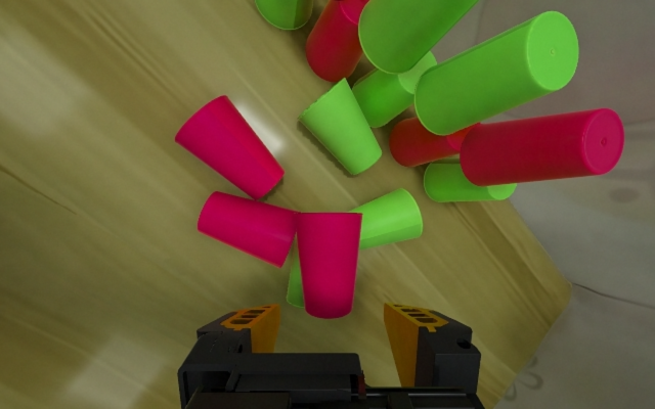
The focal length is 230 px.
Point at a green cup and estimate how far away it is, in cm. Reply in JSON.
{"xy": [355, 151], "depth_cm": 23.5}
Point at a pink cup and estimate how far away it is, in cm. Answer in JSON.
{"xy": [324, 284], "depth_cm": 18.3}
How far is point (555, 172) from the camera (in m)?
0.164
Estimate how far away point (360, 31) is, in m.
0.180
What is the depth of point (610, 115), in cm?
14.9
